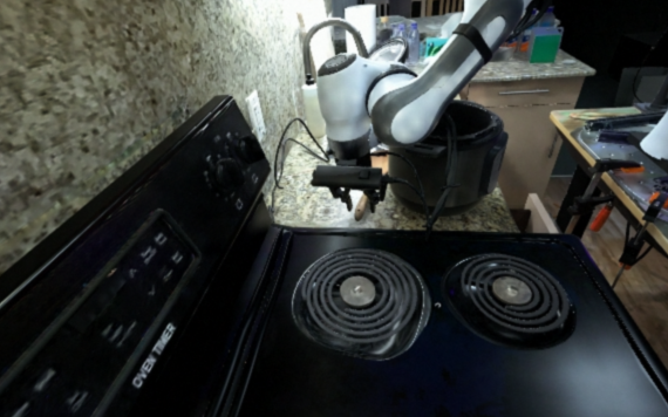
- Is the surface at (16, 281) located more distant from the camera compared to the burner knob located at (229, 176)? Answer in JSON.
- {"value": false}
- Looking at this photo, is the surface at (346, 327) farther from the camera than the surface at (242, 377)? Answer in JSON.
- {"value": true}
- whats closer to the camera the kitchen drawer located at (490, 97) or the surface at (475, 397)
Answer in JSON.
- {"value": "surface at (475, 397)"}
